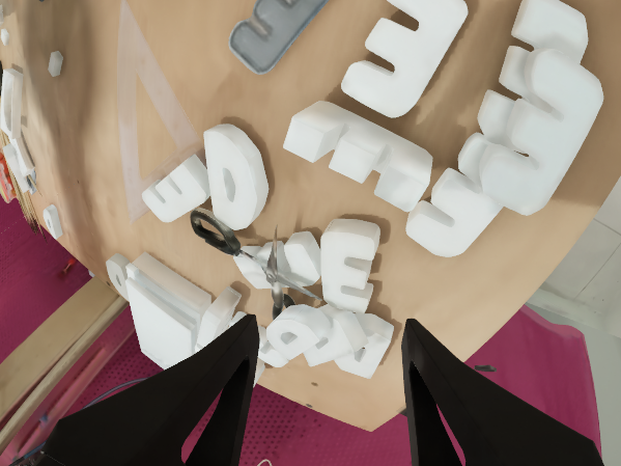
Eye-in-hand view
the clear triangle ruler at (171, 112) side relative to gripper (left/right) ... left
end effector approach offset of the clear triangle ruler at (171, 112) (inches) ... 4.7
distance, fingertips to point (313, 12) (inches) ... 5.5
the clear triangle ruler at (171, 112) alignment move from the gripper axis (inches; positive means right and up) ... -4.4, 2.5
